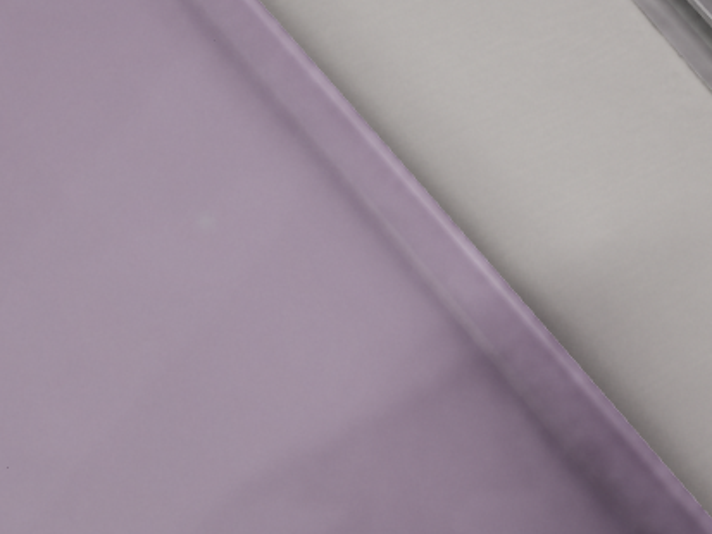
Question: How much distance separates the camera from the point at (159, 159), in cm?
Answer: ~15.8cm.

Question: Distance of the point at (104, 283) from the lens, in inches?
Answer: ~5.6in.

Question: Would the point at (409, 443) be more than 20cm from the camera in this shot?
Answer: No.

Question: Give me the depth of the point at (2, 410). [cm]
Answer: ~12.7cm.

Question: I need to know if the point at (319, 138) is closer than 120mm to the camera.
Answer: No.

